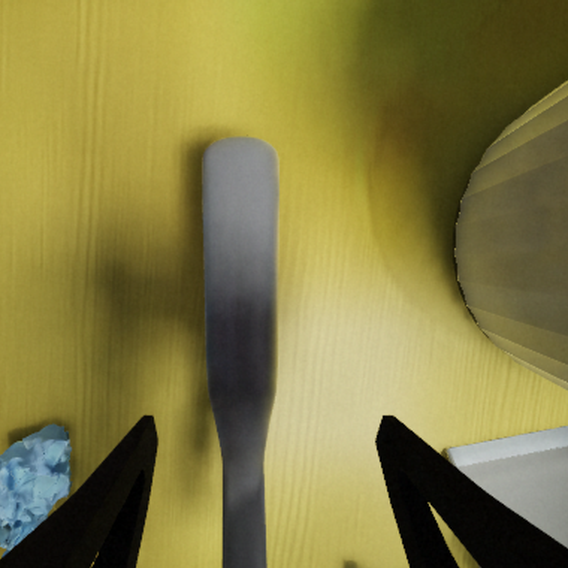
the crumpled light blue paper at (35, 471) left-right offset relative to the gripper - 12.8 cm left
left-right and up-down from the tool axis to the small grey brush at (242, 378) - 0.8 cm left; 1.7 cm down
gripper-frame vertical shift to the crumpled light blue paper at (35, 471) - 9.2 cm down
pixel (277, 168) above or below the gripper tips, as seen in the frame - above
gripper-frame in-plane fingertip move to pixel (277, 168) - 0.8 cm right; 6.9 cm up
